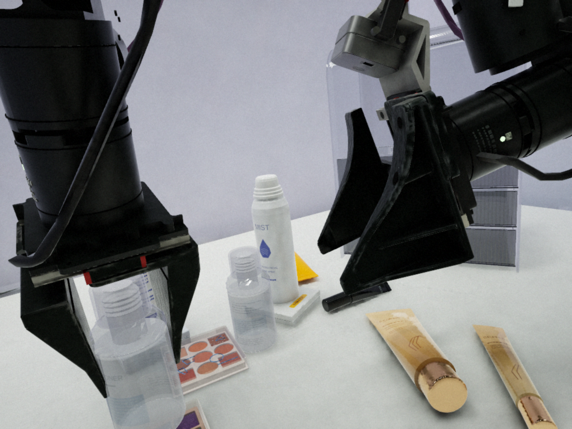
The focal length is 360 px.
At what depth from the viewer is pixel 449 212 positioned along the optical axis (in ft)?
0.694

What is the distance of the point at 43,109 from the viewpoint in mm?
168

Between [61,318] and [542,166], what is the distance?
2.931ft

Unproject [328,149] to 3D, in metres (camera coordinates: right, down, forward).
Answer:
(0.108, -0.164, 0.910)

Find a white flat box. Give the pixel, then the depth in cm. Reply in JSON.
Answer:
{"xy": [290, 316], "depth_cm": 41.7}

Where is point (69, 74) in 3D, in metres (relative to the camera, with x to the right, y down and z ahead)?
(-0.100, -0.065, 0.166)

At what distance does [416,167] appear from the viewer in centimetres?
20.5

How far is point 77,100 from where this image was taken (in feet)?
0.565

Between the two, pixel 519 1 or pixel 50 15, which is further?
pixel 519 1

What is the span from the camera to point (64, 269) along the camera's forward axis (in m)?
0.178

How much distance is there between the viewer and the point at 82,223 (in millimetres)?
196

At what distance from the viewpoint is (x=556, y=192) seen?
2.474 ft

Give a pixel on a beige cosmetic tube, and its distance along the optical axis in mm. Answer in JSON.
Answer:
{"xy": [420, 348], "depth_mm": 299}

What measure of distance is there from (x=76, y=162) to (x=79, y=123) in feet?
0.064

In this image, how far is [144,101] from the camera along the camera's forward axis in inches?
26.91

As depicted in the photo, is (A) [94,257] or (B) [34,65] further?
(A) [94,257]

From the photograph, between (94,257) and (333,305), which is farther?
(333,305)

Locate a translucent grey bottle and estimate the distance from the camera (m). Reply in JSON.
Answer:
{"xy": [247, 311], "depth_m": 0.356}

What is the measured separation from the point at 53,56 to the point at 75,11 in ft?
0.077

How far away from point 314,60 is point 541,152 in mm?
534

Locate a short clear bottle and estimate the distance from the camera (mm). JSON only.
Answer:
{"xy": [124, 357], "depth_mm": 209}
